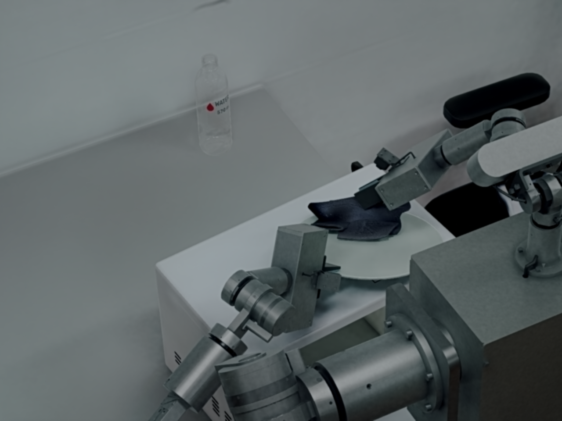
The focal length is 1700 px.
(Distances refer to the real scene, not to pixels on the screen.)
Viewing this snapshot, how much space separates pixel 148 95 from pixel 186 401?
118.1cm

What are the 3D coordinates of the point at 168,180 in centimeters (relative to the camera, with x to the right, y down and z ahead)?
(-21.8, -5.7, 328.5)

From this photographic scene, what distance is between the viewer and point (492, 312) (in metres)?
2.046

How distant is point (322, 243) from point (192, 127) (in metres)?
0.925

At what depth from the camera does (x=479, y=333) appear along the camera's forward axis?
2.022 metres

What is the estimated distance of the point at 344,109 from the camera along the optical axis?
3650 millimetres

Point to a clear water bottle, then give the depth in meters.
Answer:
(217,83), 3.216 meters

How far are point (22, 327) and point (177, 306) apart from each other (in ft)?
1.343

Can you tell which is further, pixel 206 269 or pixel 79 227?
pixel 79 227

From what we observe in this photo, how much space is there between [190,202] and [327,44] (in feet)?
1.654

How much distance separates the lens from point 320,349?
288.8 cm

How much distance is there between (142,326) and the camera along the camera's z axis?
300.0 cm

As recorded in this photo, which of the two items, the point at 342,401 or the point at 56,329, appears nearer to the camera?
the point at 342,401

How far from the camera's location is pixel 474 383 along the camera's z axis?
207.4 centimetres

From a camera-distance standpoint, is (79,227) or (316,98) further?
(316,98)

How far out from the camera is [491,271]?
6.881ft

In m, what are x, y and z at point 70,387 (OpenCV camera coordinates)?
(-0.358, 0.302, 2.899)

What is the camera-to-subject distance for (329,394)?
2.037 metres
